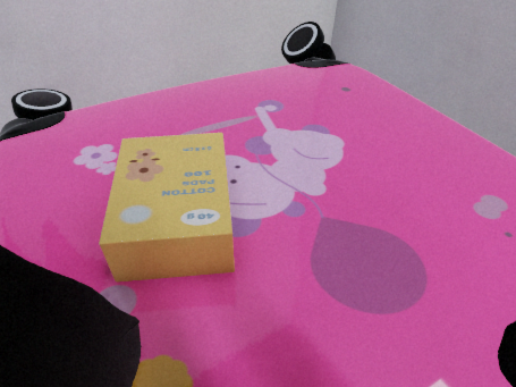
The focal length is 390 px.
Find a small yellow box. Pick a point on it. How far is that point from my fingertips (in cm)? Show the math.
Where the fingertips would meet: pixel (318, 308), depth ≈ 9.3 cm
Small yellow box: pixel (171, 175), depth ≈ 22.4 cm
Forward = object depth − fingertip depth = 22.4 − 9.3 = 13.1 cm
Right of the fingertips ≈ -6.1 cm
Down from the fingertips ≈ -5.2 cm
Total distance = √(forward² + right² + down²) = √(13.1² + (-6.1)² + (-5.2)²) = 15.4 cm
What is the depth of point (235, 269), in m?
0.217
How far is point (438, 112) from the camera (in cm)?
35.3
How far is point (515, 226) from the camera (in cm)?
24.5
